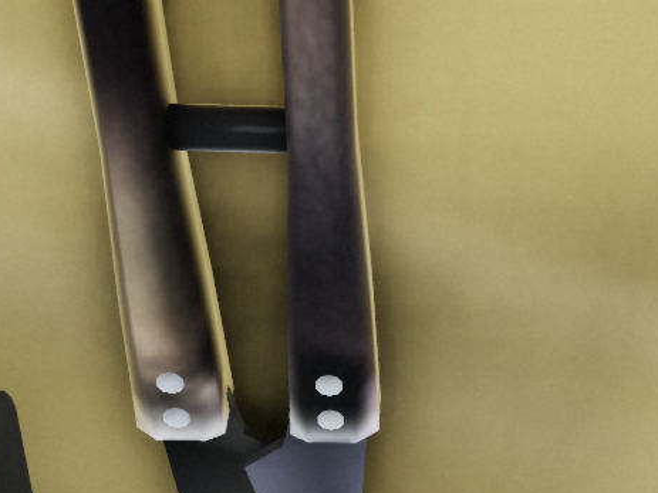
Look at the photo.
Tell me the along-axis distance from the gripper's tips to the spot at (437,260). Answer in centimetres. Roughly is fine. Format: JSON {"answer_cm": 3}
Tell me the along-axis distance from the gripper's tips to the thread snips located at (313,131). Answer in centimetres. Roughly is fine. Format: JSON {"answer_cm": 2}
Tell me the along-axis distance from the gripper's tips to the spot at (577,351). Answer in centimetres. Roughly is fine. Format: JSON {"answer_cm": 4}
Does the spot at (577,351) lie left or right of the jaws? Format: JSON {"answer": "right"}
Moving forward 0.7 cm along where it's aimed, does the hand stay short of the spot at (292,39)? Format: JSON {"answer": true}
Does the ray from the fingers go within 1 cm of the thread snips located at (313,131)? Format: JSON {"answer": false}
